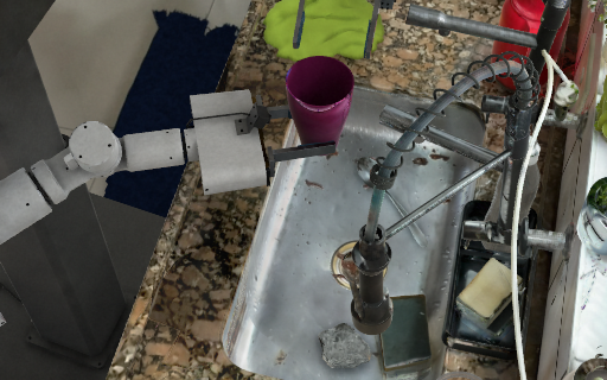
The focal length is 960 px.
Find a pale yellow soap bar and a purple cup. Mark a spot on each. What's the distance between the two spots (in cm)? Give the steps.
Pale yellow soap bar: pixel (490, 299), depth ≈ 135.1 cm
Purple cup: pixel (312, 80), depth ≈ 136.2 cm
Gap across the image ≈ 39.7 cm
Depth gap = 136.2 - 135.1 = 1.1 cm
Distance = sqrt(gap across the image^2 + depth gap^2) = sqrt(39.7^2 + 1.1^2) = 39.7 cm
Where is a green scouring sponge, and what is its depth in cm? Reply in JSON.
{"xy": [407, 321], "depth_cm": 149.0}
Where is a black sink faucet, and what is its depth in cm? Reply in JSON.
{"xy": [569, 92], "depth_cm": 127.3}
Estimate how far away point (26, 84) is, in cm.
134.8
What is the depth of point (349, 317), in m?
1.52
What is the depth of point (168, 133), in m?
1.34
